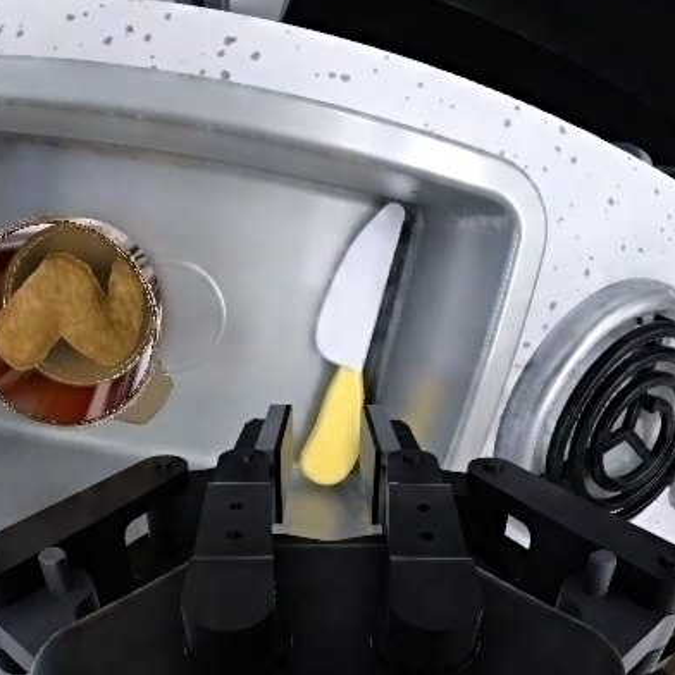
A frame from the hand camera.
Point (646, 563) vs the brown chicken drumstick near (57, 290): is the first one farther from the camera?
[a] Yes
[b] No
b
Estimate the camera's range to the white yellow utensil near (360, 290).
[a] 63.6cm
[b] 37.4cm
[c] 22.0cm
c
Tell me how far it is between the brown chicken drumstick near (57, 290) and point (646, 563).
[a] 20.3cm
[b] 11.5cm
a
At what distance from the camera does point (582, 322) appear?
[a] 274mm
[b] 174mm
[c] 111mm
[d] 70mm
b
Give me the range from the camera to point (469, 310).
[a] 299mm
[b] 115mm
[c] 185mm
c
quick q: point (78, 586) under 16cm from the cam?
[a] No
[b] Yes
b
